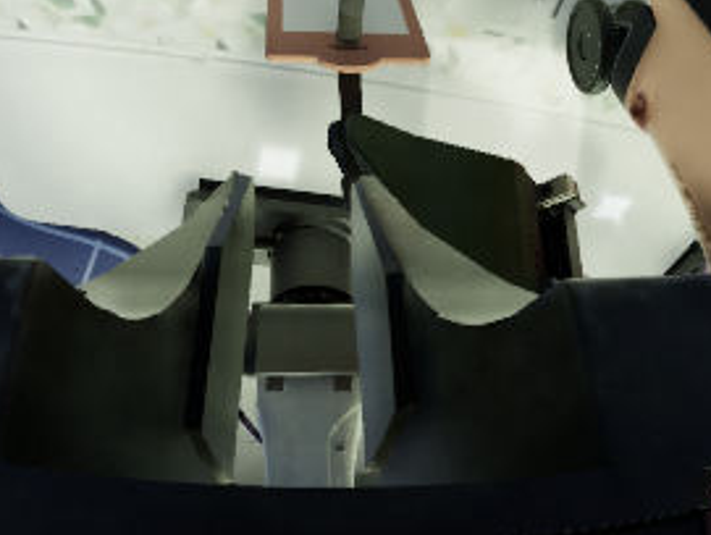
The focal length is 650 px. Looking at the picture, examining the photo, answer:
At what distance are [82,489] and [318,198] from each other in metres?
0.46

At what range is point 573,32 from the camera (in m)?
0.36

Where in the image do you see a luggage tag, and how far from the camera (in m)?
(331, 22), 0.253 m

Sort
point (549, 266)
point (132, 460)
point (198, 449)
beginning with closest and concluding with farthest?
point (132, 460) < point (198, 449) < point (549, 266)

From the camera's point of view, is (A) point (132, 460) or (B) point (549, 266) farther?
(B) point (549, 266)

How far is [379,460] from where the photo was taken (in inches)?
4.51

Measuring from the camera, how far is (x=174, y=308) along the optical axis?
0.07 meters

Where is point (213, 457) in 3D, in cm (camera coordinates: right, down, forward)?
(-2.1, 3.0, 9.5)

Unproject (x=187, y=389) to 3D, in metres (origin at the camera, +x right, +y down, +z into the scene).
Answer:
(-0.022, 0.017, 0.084)

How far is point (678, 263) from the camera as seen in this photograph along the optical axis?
0.59m

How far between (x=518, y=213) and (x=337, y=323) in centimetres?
17.5

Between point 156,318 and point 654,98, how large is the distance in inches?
10.72

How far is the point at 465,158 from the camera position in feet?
0.80

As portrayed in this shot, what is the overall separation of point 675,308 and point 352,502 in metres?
0.02

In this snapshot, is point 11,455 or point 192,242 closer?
point 11,455

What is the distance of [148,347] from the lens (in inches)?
2.41

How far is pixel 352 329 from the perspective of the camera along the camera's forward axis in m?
0.39

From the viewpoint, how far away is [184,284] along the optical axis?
8.2 centimetres
